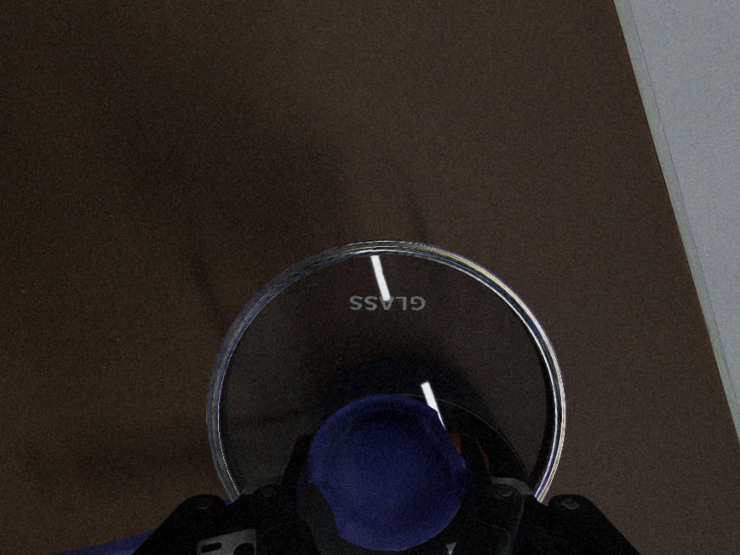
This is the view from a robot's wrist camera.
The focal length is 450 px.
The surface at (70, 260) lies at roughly 36.0 centimetres from the camera.
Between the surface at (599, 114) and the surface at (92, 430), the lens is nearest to the surface at (599, 114).
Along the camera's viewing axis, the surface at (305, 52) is 33.0 centimetres out.
